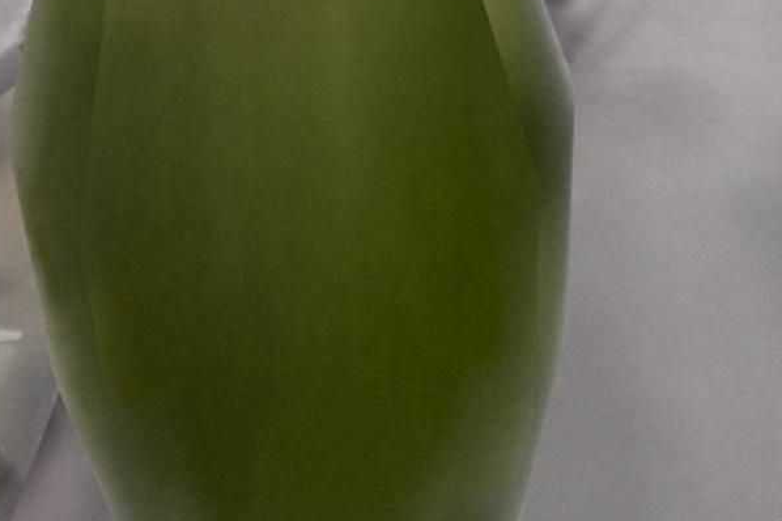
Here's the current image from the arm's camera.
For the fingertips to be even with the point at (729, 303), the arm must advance 7 in.
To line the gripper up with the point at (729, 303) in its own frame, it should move 5 in right and 3 in down.
